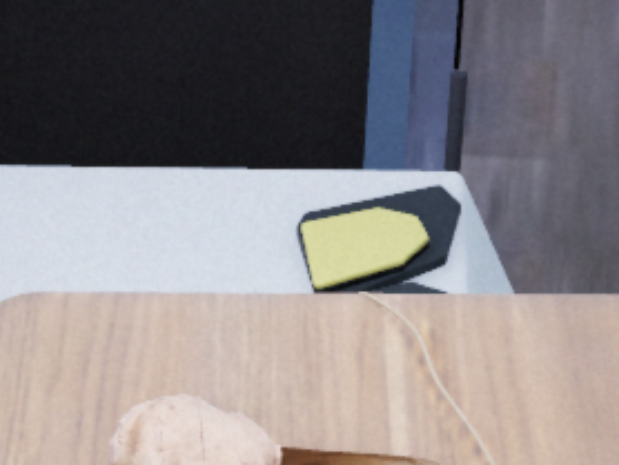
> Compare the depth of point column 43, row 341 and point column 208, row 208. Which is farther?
point column 208, row 208
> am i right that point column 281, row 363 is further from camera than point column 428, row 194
no
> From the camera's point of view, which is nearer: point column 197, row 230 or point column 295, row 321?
point column 295, row 321
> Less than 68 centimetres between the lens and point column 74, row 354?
no
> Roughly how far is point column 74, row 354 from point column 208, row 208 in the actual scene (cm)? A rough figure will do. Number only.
117
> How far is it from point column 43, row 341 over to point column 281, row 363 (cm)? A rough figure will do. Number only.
13
